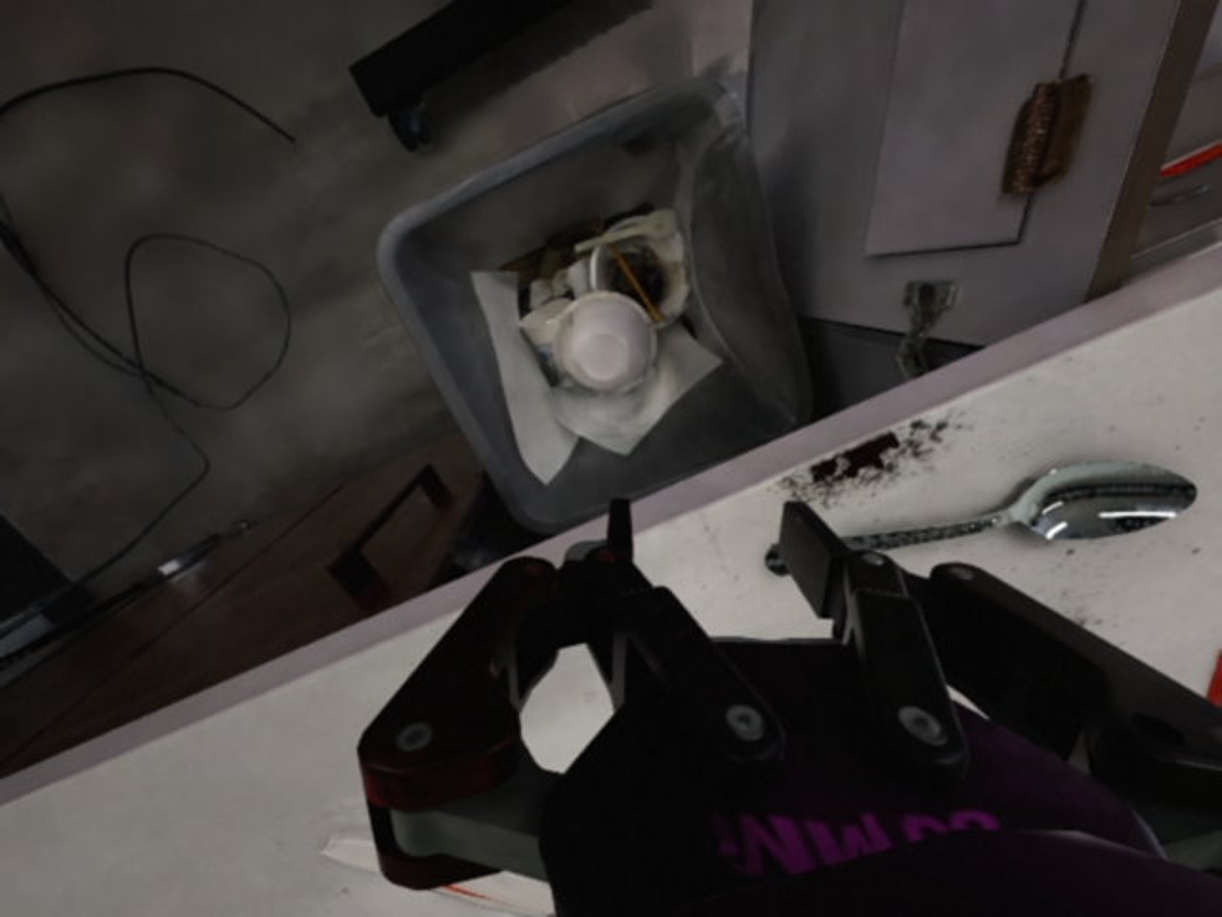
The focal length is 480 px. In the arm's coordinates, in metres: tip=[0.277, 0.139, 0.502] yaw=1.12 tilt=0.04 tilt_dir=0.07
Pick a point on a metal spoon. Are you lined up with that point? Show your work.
Metal spoon: pixel (1091, 511)
Where the gripper would land: (627, 342)
Offset right in the picture: about 0.212 m
Offset up in the picture: about -0.026 m
Picture right, in the arm's axes = (cos(yaw), sin(yaw)) = (cos(1.12), sin(1.12)) = (0.436, 0.900)
Picture up, in the arm's axes = (-sin(yaw), cos(yaw)) = (-0.900, 0.436)
Move = offset right * picture right + offset up * picture up = 0.212 * (0.436, 0.900) + (-0.026) * (-0.900, 0.436) = (0.116, 0.179) m
New position = tip + move = (0.277, 0.139) + (0.116, 0.179) = (0.393, 0.318) m
Distance to move = sqrt(0.116^2 + 0.179^2) = 0.213 m
Lined up (within 0.02 m)? 0.213 >= 0.02, so no
